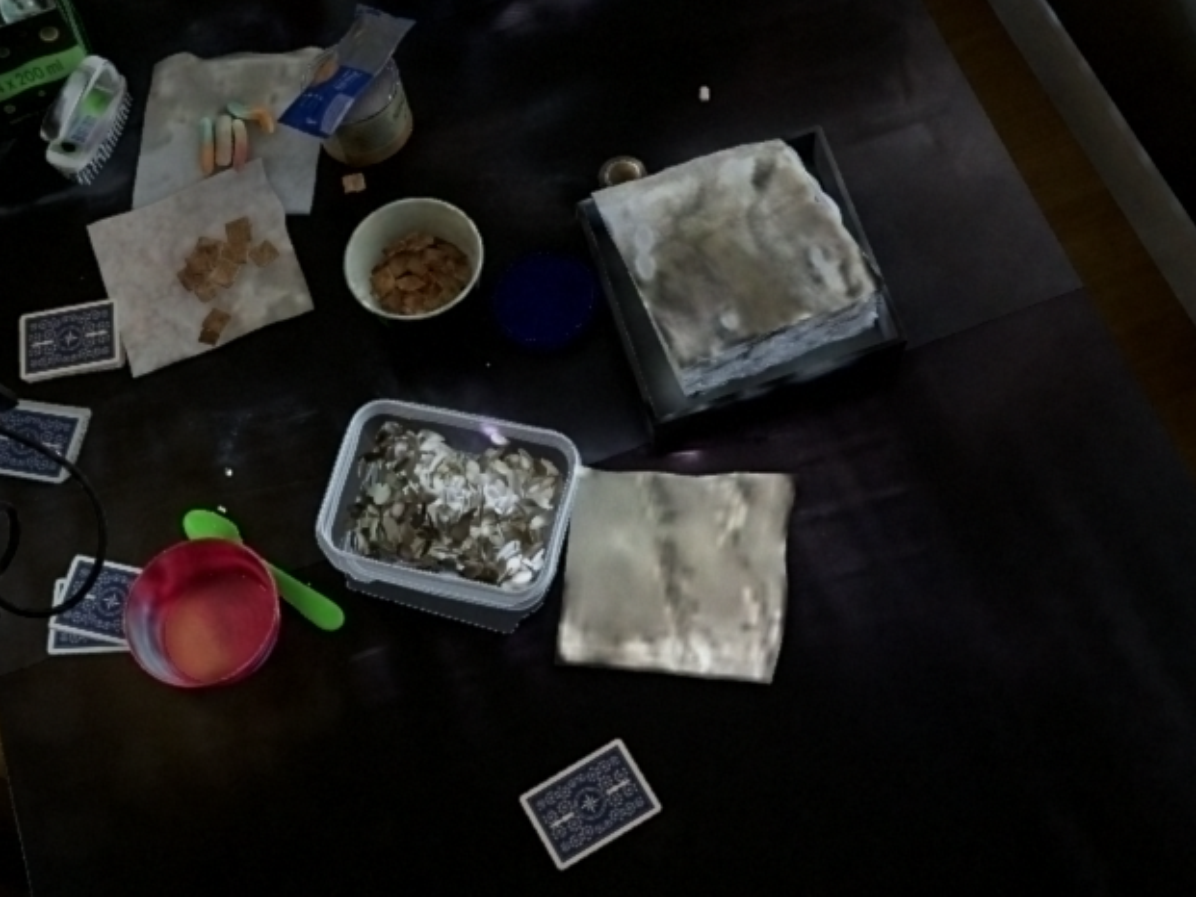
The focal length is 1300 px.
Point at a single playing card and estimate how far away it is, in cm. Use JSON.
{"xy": [599, 801], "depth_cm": 96.7}
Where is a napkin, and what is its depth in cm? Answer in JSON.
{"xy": [682, 603], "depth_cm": 101.3}
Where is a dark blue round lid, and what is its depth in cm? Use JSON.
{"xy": [538, 285], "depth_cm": 110.5}
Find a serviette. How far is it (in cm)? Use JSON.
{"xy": [191, 93], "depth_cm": 120.7}
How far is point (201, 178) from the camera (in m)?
1.175
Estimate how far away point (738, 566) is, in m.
1.018
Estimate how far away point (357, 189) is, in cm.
115.8
